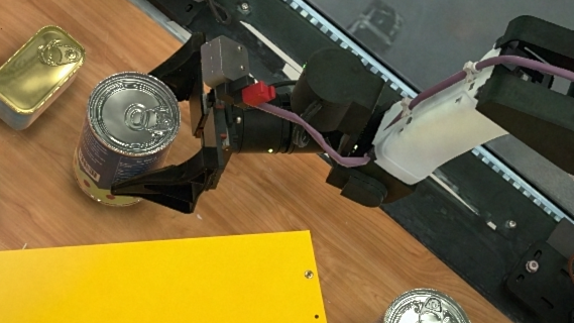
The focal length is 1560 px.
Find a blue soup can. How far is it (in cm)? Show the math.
Location: (143, 126)
Edge pixels: (103, 203), (146, 74)
Size in pixels = sqrt((146 - 103)**2 + (203 - 74)**2) = 136 px
Actual size ~ 13.3 cm
Distance from the camera = focal length * actual size / size in pixels = 1560 * 13.3 / 136 = 152.6 cm
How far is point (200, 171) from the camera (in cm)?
137.6
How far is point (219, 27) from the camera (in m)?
1.610
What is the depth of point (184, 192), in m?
1.435
